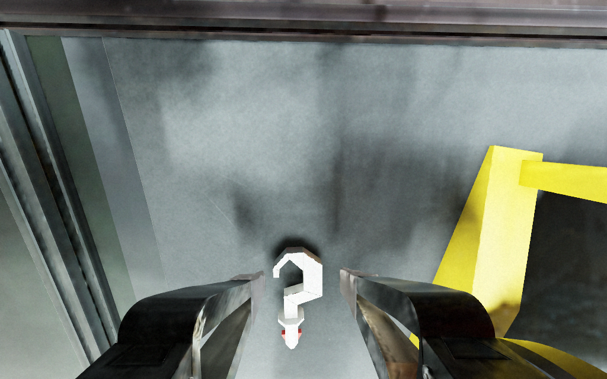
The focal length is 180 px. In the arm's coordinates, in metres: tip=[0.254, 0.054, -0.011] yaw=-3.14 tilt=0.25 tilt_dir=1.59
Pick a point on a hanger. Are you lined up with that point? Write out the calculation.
Hanger: pixel (311, 270)
Spot straight below the gripper: (302, 269)
Offset right in the picture ≈ 0.007 m
Offset up in the picture ≈ 0.000 m
Picture right, in the arm's axes = (cos(yaw), sin(yaw)) = (cos(-3.14), sin(-3.14)) = (-1.000, -0.002)
Picture up, in the arm's axes = (-sin(yaw), cos(yaw)) = (0.002, -1.000)
Move = offset right × picture right + offset up × picture up = 0.007 × (-1.000, -0.002) + 0.000 × (0.002, -1.000) = (-0.007, 0.000) m
Goal = tip + move = (0.254, 0.054) + (-0.007, 0.000) = (0.247, 0.054) m
Length of the move = √((-0.007)² + 0.000²) = 0.007 m
Lined up (within 0.02 m)? 0.007 < 0.02, so yes
